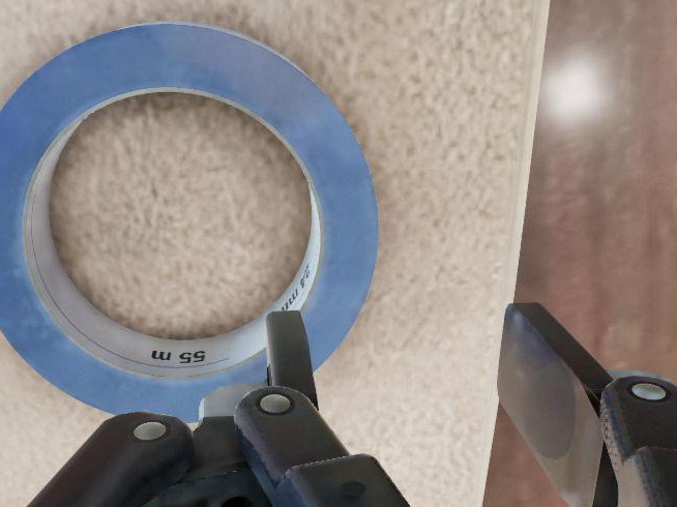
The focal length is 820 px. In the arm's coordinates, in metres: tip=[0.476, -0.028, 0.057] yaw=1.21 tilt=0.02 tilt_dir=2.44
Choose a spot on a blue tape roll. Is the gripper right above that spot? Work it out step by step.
Blue tape roll: at (9, 180)
Spot straight below the gripper: (358, 261)
Gap right in the picture ~ -0.090 m
Gap up in the picture ~ 0.026 m
Picture right, in the arm's axes = (cos(yaw), sin(yaw)) = (cos(1.21), sin(1.21)) = (0.353, 0.936)
Picture up, in the arm's axes = (-sin(yaw), cos(yaw)) = (-0.936, 0.353)
Move = gap right * picture right + gap up * picture up = -0.090 * (0.353, 0.936) + 0.026 * (-0.936, 0.353) = (-0.056, -0.075) m
Target = tip + move = (0.476, -0.028) + (-0.056, -0.075) = (0.420, -0.103) m
Distance to move = sqrt((-0.056)**2 + (-0.075)**2) = 0.094 m
Lined up (within 0.02 m)? 0.094 >= 0.02, so no
